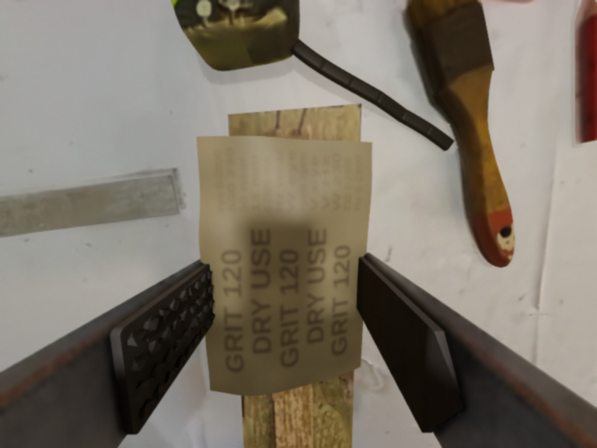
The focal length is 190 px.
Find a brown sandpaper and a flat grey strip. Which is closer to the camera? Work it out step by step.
Brown sandpaper: at (274, 337), depth ≈ 7.6 cm
Flat grey strip: at (83, 200), depth ≈ 12.9 cm
Compare the depths: 7.6 < 12.9
Answer: brown sandpaper
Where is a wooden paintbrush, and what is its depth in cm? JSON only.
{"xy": [490, 214], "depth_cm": 12.0}
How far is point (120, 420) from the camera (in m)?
0.038
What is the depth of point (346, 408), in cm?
11.1
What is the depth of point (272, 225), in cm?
7.2
